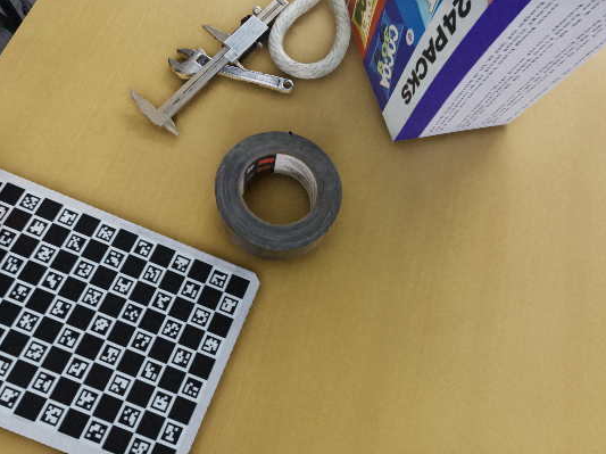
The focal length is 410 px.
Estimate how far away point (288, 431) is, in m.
0.378
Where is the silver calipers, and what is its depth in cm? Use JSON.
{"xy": [245, 39], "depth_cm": 48.9}
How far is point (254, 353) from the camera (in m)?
0.395
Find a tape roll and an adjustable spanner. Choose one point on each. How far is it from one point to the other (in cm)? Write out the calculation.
Tape roll: pixel (288, 154), depth ~ 41.5 cm
Adjustable spanner: pixel (279, 82), depth ~ 48.8 cm
Difference in the image plane ~ 10.0 cm
Depth difference = 48.8 - 41.5 = 7.3 cm
Total distance = sqrt(difference in the image plane**2 + depth difference**2) = sqrt(10.0**2 + 7.3**2) = 12.4 cm
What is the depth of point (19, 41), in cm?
46.1
